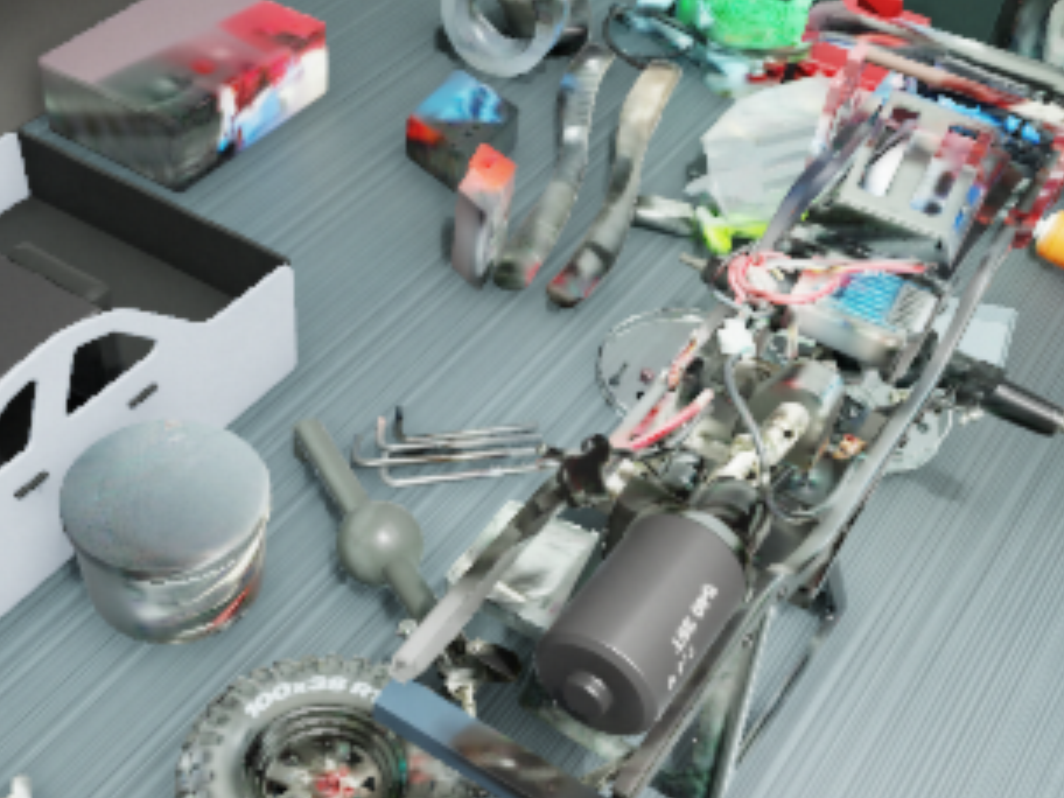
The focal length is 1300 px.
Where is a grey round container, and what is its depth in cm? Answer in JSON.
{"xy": [138, 547], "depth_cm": 47.3}
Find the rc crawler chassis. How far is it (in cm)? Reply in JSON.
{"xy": [939, 110], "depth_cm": 46.0}
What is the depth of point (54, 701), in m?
0.490
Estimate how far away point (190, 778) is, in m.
0.428
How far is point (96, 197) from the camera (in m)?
0.620
